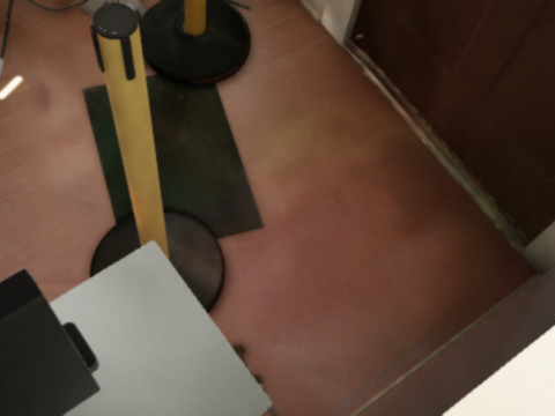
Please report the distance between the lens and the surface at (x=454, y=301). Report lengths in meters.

1.99

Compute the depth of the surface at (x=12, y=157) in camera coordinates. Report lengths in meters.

2.04

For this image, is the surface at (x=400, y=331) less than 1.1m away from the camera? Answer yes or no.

no

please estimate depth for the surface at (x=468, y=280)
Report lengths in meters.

2.02

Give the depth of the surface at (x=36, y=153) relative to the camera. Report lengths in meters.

2.06

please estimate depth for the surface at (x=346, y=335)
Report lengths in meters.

1.91

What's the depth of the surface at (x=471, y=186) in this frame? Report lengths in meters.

2.14

